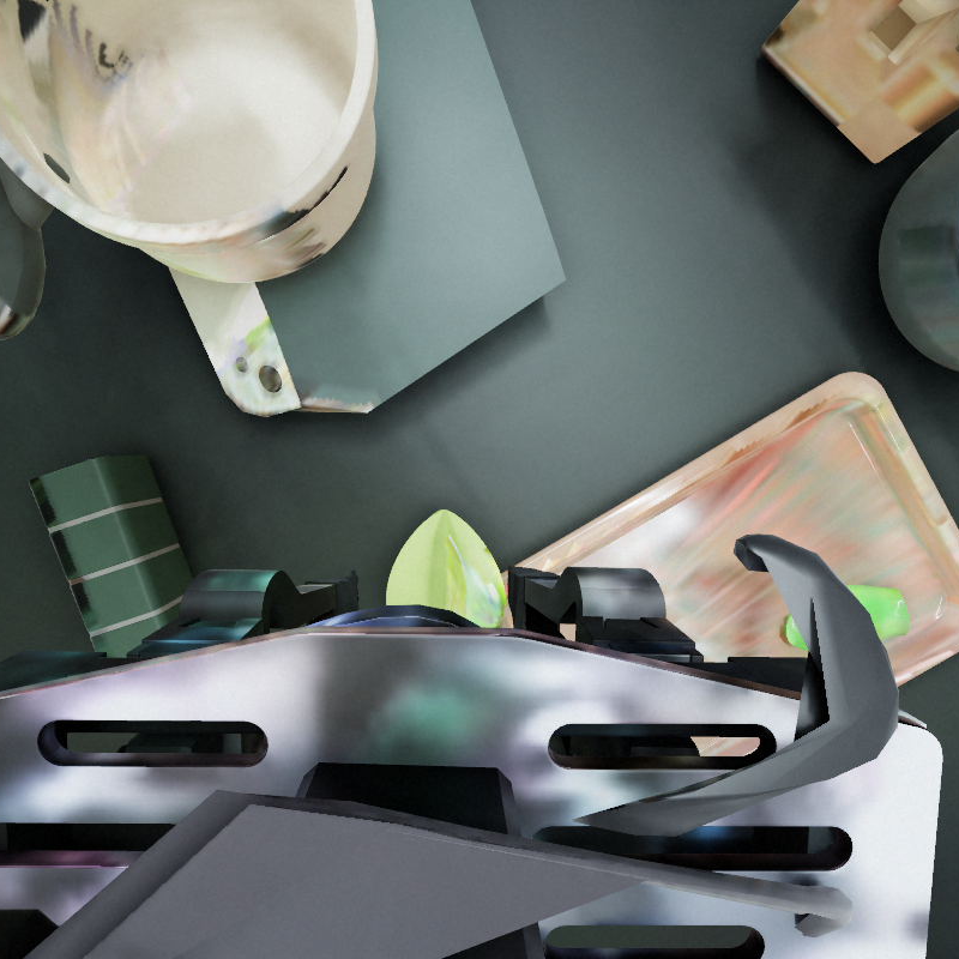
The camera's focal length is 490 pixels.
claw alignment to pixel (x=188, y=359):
0.123 m to the left, 0.096 m up
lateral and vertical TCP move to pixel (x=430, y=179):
0.002 m to the left, 0.164 m up
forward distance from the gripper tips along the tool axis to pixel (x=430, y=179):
0.030 m
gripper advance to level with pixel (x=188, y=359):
0.064 m
